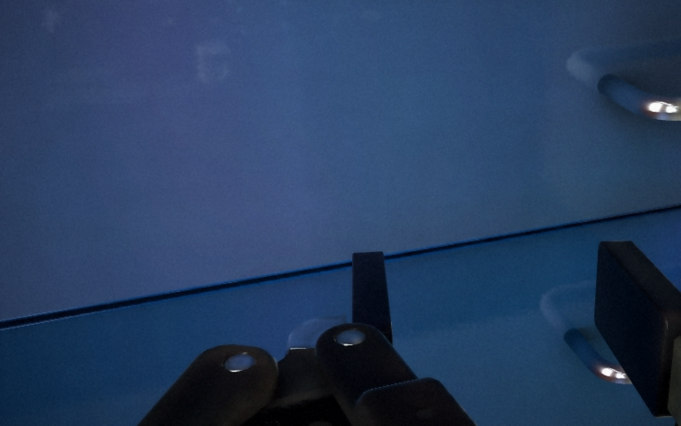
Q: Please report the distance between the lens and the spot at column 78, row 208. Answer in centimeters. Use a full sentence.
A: From the viewpoint of this photo, the spot at column 78, row 208 is 21.6 centimeters away.
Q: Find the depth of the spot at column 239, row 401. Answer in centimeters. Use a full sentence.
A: From the lens, the spot at column 239, row 401 is about 10.8 centimeters away.
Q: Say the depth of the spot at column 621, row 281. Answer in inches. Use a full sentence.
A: The spot at column 621, row 281 has a depth from the camera of 5.9 inches.
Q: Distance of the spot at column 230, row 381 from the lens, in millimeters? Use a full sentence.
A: The range from the camera to the spot at column 230, row 381 is 112 millimeters.
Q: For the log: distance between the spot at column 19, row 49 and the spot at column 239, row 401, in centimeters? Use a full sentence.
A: The 3D distance between the spot at column 19, row 49 and the spot at column 239, row 401 comes to 12.9 centimeters.
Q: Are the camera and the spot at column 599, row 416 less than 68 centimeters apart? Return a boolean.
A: True
